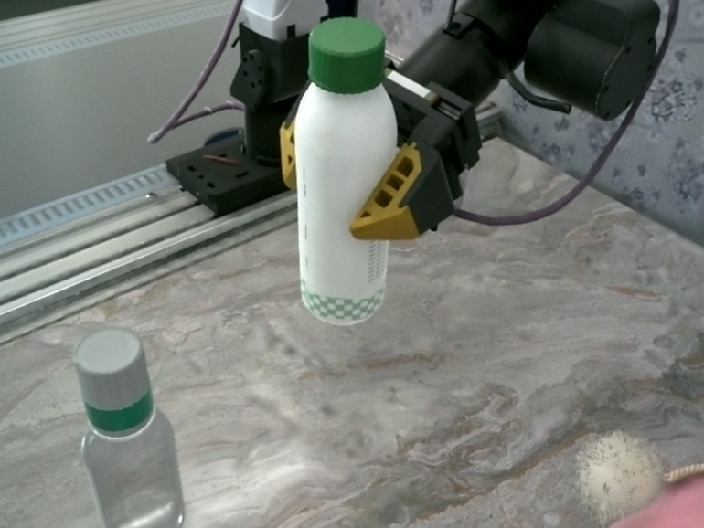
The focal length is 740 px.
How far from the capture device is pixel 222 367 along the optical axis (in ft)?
1.879

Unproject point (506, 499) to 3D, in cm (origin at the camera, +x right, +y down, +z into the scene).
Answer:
(10.3, 15.7, 49.6)

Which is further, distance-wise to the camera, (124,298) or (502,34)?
(124,298)

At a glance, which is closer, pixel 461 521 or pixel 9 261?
pixel 461 521

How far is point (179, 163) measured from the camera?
74.7 centimetres

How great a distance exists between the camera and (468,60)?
0.470 m

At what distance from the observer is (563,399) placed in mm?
568

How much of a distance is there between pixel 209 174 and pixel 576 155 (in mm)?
430

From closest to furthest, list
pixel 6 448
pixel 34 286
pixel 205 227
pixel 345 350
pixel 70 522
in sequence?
1. pixel 70 522
2. pixel 6 448
3. pixel 345 350
4. pixel 34 286
5. pixel 205 227

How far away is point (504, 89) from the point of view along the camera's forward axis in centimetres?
92.4

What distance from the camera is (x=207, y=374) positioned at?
56.6 centimetres

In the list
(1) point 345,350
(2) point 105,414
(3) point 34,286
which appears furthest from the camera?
(3) point 34,286

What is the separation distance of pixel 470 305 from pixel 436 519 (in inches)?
8.46

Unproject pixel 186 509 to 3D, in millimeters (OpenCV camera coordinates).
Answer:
(-106, 158, 476)

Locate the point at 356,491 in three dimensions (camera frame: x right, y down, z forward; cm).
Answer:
(0.3, 15.2, 49.4)

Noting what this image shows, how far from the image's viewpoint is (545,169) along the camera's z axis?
2.722 feet

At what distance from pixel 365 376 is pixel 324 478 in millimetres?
98

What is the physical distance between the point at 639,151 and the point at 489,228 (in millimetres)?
211

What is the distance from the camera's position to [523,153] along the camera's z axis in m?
0.855

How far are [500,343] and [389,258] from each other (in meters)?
0.138

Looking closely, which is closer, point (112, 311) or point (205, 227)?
point (112, 311)

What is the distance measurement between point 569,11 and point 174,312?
37.7 centimetres

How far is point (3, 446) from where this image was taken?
50.5cm
